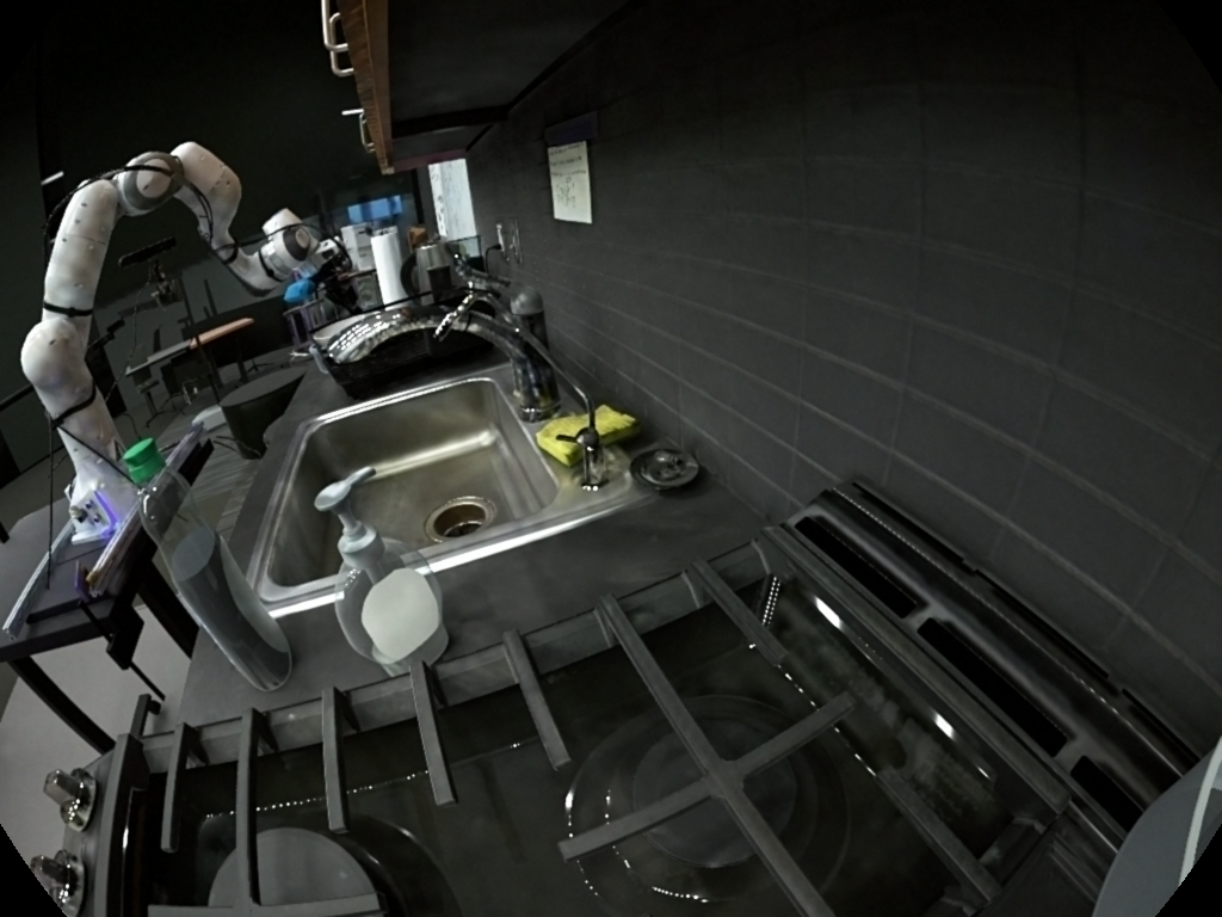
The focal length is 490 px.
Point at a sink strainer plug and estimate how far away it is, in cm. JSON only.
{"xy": [659, 465], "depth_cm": 54.9}
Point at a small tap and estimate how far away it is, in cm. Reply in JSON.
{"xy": [591, 450], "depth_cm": 53.3}
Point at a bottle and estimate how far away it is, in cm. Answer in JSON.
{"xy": [202, 558], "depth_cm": 26.5}
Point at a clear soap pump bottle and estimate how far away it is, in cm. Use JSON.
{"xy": [401, 594], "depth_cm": 31.8}
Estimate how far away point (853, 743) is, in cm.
22.8
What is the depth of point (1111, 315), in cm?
13.4
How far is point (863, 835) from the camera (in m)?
0.181
